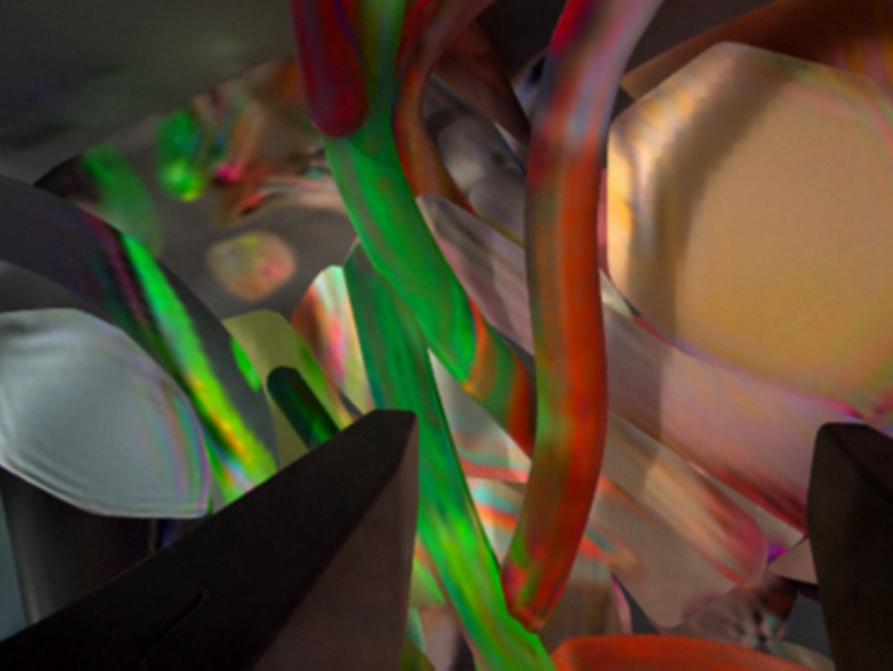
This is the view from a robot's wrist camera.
How far is the long curved tube at (591, 42) from the fingertips, broken down into sideways, up-down and forward-back? Answer: Looks like 2 mm left, 34 mm up and 31 mm forward.
What forward advance puts the fingertips level with the curved multicolored band at (221, 384)? Answer: 43 mm from the fingertips.
Tell me how the hand must move, in its own frame, to be at the point at (326, 23). Answer: 31 mm left, 34 mm up and 37 mm forward in the hand's frame.
Does the peach shell at (761, 156) lie closer than 200 mm to the tips of the claw? Answer: yes
Is the curved multicolored band at (221, 384) on the left or right of the gripper as seen in the photo? Answer: left
Q: fingertip offset to the point at (307, 141) in gripper frame? Answer: Travel 46 mm left, 5 mm up and 102 mm forward.
